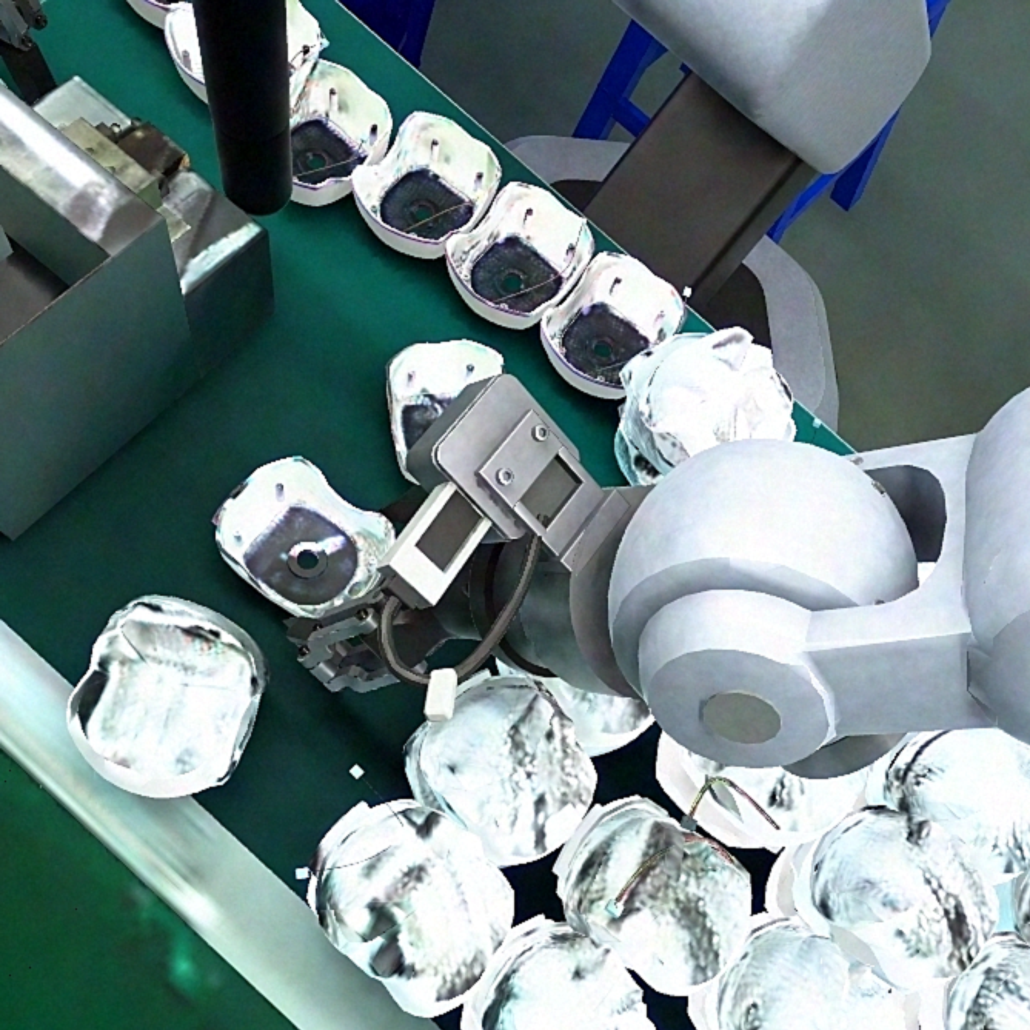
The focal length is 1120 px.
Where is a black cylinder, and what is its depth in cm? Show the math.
Pixel: (257, 142)
Edges: (209, 109), (290, 105)
Size in pixels = √((290 - 209)² + (109 - 105)²) = 81 px
Actual size ≈ 3.6 cm
Depth = focal length × actual size / size in pixels = 1120 × 3.6 / 81 = 49.8 cm
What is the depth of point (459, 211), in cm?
69.3
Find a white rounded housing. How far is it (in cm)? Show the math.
Pixel: (150, 721)
Edges: (124, 789), (207, 608)
Size in pixels = √((207 - 124)² + (789 - 608)²) = 199 px
Actual size ≈ 9.0 cm
Depth = focal length × actual size / size in pixels = 1120 × 9.0 / 199 = 50.7 cm
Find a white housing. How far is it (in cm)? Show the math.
Pixel: (428, 142)
Edges: (391, 149), (471, 229)
Size in pixels = √((471 - 391)² + (229 - 149)²) = 113 px
Actual size ≈ 6.7 cm
Depth = focal length × actual size / size in pixels = 1120 × 6.7 / 113 = 66.4 cm
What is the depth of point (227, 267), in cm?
56.2
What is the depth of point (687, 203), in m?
0.991
